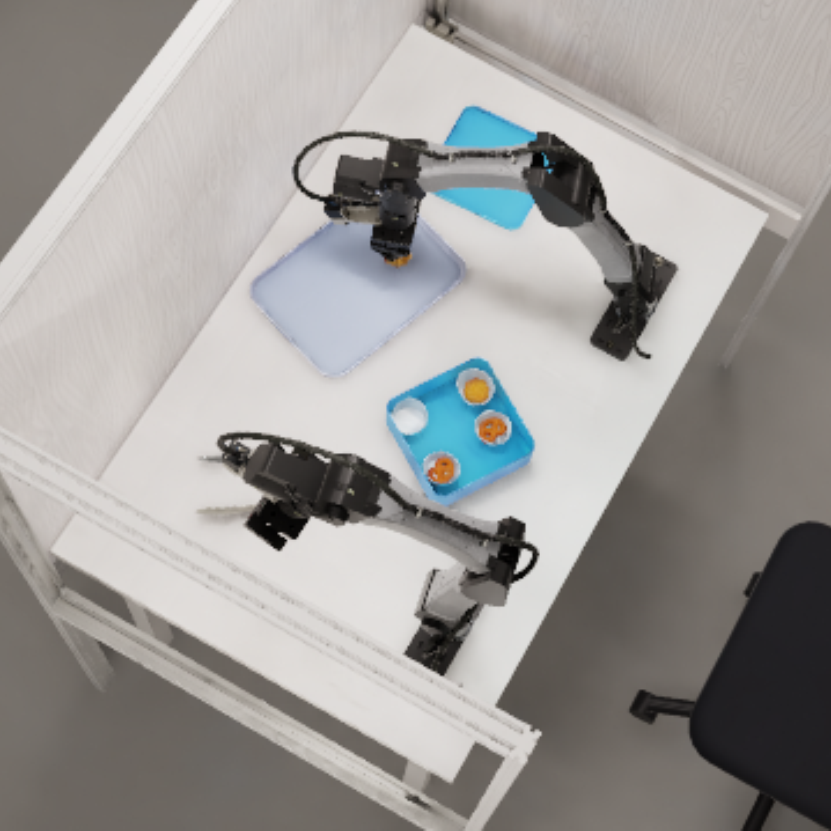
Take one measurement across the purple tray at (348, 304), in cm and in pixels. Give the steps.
Actual span ≈ 22.0 cm
Edge pixels: (317, 230), (398, 330)
Span in pixels = √((398 − 317)² + (330 − 230)²) = 129 px
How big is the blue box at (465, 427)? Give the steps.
Actual span ≈ 19.4 cm
Edge pixels: (405, 458), (513, 404)
Span in pixels = √((513 − 405)² + (458 − 404)²) = 121 px
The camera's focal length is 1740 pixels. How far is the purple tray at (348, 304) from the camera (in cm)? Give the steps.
Distance = focal length × actual span / span in pixels = 1740 × 22.0 / 129 = 296.7 cm
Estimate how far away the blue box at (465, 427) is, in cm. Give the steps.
Distance = focal length × actual span / span in pixels = 1740 × 19.4 / 121 = 279.0 cm
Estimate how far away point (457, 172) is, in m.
2.539
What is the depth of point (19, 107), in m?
3.713
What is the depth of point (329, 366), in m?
2.800
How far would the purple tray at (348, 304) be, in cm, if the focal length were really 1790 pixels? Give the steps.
Distance = focal length × actual span / span in pixels = 1790 × 22.0 / 129 = 305.3 cm
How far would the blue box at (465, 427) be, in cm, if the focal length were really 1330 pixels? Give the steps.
Distance = focal length × actual span / span in pixels = 1330 × 19.4 / 121 = 213.2 cm
